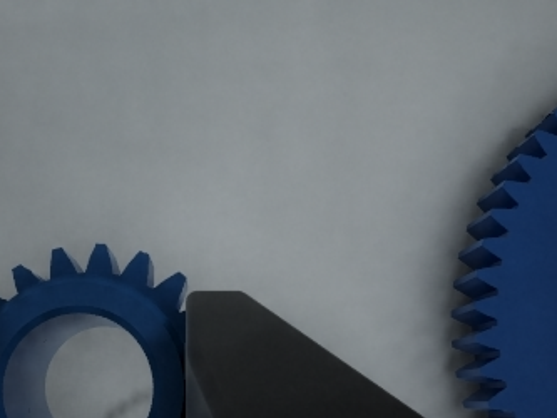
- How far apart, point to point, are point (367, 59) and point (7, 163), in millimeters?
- 43 millimeters
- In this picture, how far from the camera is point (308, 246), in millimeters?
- 118 millimeters
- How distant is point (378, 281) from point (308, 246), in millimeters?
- 9 millimeters
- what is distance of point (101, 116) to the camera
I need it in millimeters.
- 119 millimeters
